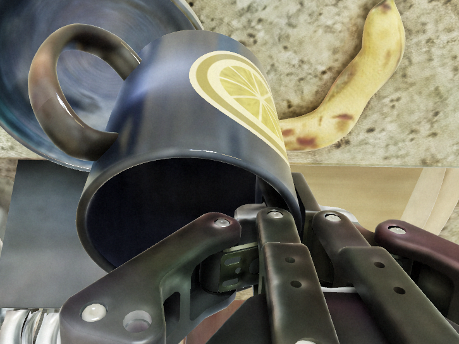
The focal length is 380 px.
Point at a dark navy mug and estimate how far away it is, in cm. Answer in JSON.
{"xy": [161, 169], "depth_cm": 22.1}
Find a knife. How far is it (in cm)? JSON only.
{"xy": [11, 338], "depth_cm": 41.4}
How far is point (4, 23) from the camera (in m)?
0.30
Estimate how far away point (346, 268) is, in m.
0.10
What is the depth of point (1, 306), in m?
0.42
